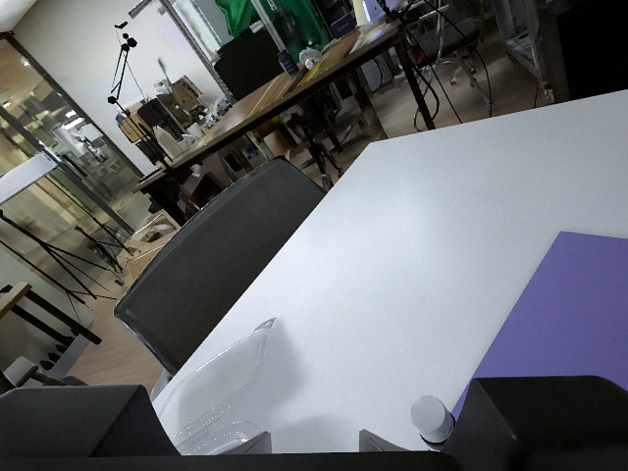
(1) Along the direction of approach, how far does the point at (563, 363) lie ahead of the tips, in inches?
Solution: 3.9 inches
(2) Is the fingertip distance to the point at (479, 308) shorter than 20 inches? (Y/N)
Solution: Y
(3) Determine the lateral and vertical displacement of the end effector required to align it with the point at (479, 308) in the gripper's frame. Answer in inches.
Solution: right by 6.2 inches, then down by 1.9 inches
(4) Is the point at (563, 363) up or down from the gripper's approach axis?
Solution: down
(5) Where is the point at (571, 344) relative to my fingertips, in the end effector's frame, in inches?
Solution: right by 7.6 inches, then down by 1.5 inches, then forward by 4.3 inches
